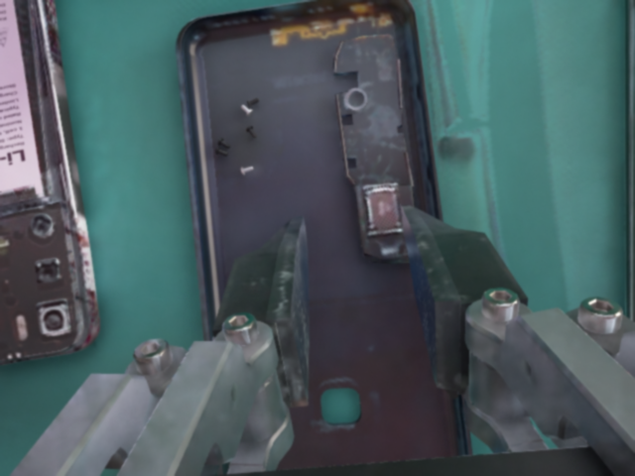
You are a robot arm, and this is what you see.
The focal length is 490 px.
Q1. State how much farther from the camera the spot at (x=331, y=218) is than the spot at (x=289, y=422). I need it in m. Use a full sentence.
A1. The difference in camera distance, the spot at (x=331, y=218) minus the spot at (x=289, y=422), is 0.074m.

Q2. Is the black cover plate at (x=380, y=191) more than 0.21m from where the picture was taken? Reply YES or NO.
A2. NO

Q3. From the camera, how far is the spot at (x=305, y=328) (m)? Use a full sentence.
A3. The spot at (x=305, y=328) has a depth from the camera of 0.104m.

Q4. How far is the spot at (x=58, y=244) from me, looking through this camera (m)? Use a full sentence.
A4. The distance between the lens and the spot at (x=58, y=244) is 0.156m.

